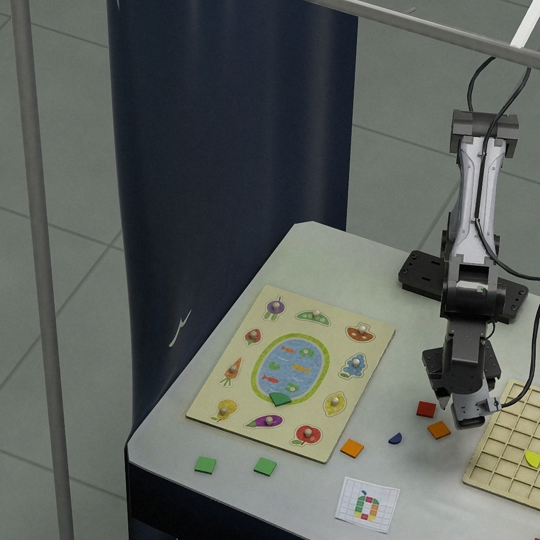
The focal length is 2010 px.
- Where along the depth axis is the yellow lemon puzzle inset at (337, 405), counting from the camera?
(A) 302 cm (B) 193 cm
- A
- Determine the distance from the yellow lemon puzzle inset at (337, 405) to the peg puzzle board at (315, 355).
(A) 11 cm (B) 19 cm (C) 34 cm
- A
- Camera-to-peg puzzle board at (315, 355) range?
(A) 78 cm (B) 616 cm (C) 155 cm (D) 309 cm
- D
